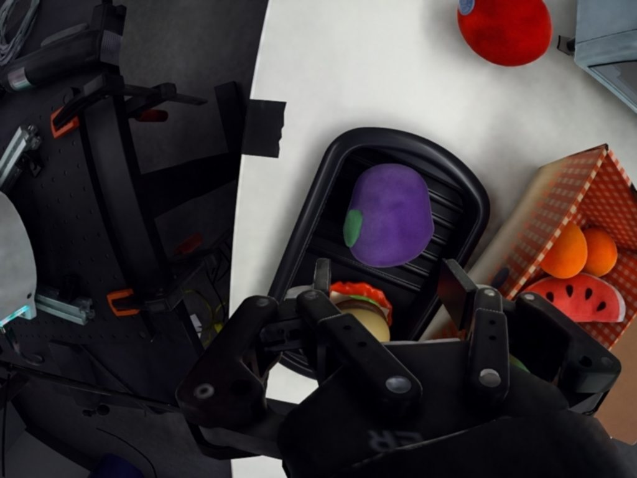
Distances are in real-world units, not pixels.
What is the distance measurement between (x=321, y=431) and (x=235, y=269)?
25.4 centimetres

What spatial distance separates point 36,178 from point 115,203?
0.13 metres

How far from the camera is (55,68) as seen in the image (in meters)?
0.20

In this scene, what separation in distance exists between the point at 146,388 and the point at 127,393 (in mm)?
100

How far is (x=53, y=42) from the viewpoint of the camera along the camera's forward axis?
0.620ft

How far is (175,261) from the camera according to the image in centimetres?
35.7

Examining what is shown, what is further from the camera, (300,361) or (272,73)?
(300,361)

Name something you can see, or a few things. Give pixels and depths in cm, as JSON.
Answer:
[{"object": "purple eggplant plushie", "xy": [400, 221], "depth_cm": 20.9}]

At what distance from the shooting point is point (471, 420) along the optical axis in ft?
0.20

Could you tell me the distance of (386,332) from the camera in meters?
0.25

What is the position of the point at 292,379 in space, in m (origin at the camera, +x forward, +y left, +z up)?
(0.347, 0.032, -0.169)

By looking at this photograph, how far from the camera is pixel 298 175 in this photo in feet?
0.88

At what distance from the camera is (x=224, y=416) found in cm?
6.7

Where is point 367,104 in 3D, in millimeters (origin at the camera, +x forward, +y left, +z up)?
(246, -42, 114)

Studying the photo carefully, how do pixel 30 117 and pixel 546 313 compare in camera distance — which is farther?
pixel 30 117

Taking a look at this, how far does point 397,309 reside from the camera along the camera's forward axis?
0.999 ft

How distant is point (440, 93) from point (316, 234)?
17.0 centimetres

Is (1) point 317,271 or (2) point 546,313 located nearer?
(2) point 546,313
